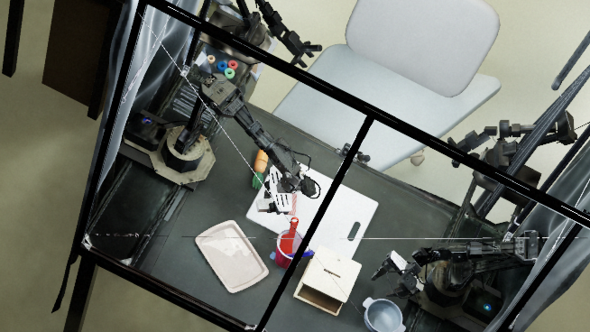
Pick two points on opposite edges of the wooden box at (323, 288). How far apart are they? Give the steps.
Actual span: about 18.5 cm
Opposite edges: (315, 308), (340, 254)
Span in the image = sqrt((340 - 315)^2 + (308 - 254)^2) = 60 px
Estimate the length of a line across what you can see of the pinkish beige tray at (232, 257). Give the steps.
Actual span: about 22.5 cm
Opposite edges: (212, 227), (251, 285)
Span in the image = sqrt((251 - 212)^2 + (285 - 227)^2) = 70 px
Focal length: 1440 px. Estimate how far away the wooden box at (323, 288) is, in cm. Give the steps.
Depth = focal length * actual span / span in the image = 1440 * 18.5 / 60 = 444.0 cm
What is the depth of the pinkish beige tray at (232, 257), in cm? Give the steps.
Depth = focal length * actual span / span in the image = 1440 * 22.5 / 70 = 462.9 cm
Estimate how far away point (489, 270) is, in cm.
441.4
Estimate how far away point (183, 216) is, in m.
4.51
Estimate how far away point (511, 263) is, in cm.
438.7
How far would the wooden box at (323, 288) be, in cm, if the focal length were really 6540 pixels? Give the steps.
Depth = focal length * actual span / span in the image = 6540 * 18.5 / 60 = 2016.5 cm
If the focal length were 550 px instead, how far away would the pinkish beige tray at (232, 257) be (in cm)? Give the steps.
Depth = focal length * actual span / span in the image = 550 * 22.5 / 70 = 176.8 cm
